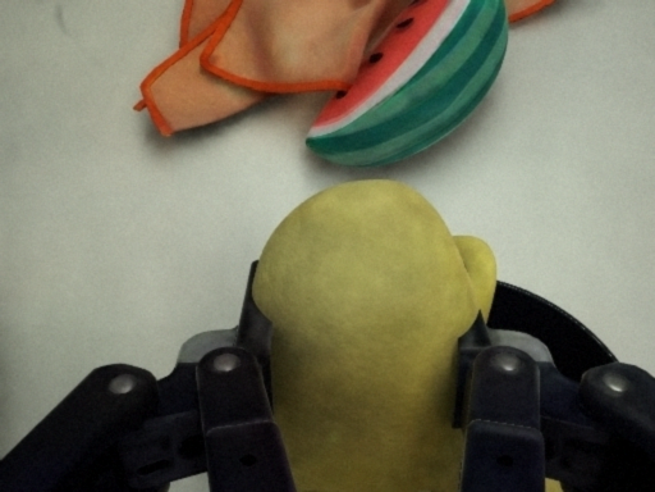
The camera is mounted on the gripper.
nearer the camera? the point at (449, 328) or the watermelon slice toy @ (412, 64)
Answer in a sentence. The point at (449, 328) is closer.
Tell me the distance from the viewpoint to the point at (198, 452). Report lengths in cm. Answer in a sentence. It's about 13.6 cm away.
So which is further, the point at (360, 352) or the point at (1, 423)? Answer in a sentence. It would be the point at (1, 423).
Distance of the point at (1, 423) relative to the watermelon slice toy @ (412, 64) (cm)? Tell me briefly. Best guess: 22.9 cm.
